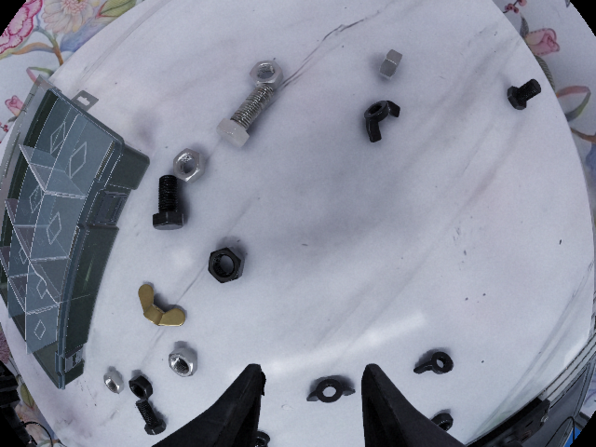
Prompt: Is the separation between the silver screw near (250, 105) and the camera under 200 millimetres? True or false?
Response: True

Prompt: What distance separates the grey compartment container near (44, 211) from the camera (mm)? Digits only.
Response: 130

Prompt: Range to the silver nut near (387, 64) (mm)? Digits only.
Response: 150

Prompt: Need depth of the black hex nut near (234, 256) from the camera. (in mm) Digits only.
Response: 160

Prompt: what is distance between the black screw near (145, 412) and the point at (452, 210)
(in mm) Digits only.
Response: 347

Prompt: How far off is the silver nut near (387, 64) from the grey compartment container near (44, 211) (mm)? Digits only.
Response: 315

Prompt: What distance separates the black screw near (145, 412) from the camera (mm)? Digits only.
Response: 162

